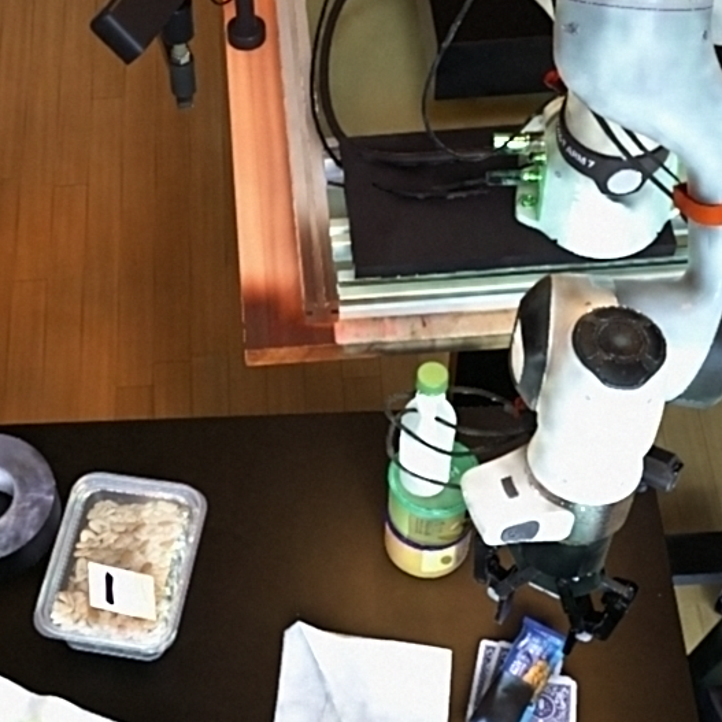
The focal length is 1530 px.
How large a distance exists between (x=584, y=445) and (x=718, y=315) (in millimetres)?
157

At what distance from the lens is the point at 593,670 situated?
4.801 ft

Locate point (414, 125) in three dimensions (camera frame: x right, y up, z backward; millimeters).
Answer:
(65, 291, -1928)

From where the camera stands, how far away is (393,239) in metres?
1.732

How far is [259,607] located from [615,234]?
1.873 feet

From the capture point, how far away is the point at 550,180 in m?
1.689

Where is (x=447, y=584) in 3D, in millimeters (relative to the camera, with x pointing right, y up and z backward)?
(85, -221, -1517)

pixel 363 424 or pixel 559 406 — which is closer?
pixel 559 406

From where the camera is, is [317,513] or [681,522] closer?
[317,513]

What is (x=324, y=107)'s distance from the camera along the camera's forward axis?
1866 mm

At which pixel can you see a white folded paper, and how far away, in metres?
(321,713), 1.424 metres

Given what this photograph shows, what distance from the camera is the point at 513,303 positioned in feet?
5.749

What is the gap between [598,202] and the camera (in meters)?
1.671

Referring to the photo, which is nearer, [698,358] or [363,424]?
[698,358]

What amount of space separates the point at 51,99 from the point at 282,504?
1.633 m

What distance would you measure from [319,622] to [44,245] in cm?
144.4

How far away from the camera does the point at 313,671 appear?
1445 millimetres

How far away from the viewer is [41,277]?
106.42 inches
